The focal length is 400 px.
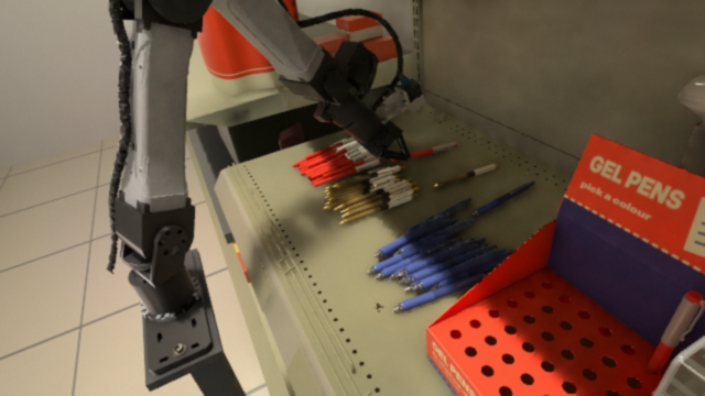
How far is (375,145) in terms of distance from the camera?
0.695 m

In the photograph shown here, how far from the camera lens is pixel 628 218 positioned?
351 millimetres

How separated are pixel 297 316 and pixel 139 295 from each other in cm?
19.1

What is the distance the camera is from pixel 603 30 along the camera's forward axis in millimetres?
550

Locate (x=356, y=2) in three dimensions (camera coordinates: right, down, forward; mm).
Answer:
(11, -563, 1160)

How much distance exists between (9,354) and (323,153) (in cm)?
150.1

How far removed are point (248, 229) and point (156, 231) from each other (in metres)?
0.235

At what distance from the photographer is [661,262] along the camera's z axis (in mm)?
331

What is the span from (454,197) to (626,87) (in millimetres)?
281

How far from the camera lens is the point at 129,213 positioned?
44.5cm

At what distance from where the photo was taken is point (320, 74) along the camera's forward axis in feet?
1.886

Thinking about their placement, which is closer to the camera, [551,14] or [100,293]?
[551,14]

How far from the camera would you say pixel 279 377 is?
3.693 feet

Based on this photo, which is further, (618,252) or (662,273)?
(618,252)

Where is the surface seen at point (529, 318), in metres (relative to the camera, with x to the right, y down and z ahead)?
(0.203, 0.138, 0.462)

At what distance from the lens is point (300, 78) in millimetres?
565

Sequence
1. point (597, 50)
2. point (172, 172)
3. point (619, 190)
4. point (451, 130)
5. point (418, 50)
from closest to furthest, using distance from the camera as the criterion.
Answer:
point (619, 190), point (172, 172), point (597, 50), point (451, 130), point (418, 50)
